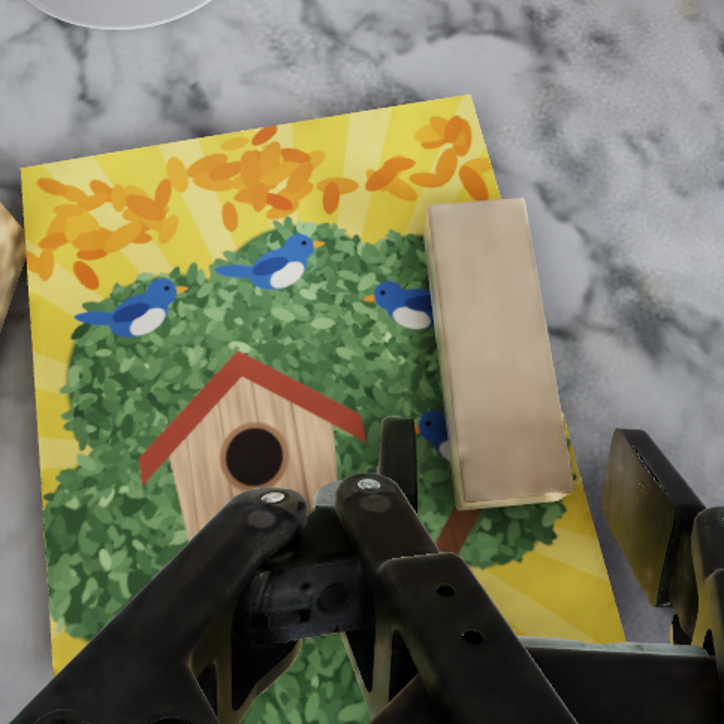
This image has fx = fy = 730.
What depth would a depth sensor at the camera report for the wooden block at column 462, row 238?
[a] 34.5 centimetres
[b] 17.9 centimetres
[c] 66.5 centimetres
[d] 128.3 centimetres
[b]
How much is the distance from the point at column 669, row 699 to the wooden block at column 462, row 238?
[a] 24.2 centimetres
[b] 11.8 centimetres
[b]
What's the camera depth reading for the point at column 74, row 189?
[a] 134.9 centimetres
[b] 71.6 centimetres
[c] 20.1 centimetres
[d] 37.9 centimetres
[c]
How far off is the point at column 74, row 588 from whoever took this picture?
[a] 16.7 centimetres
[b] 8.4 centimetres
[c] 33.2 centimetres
[a]
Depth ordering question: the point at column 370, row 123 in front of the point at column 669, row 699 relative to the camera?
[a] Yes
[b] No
[b]
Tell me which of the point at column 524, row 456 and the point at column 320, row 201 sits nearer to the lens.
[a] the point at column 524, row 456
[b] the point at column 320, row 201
[a]
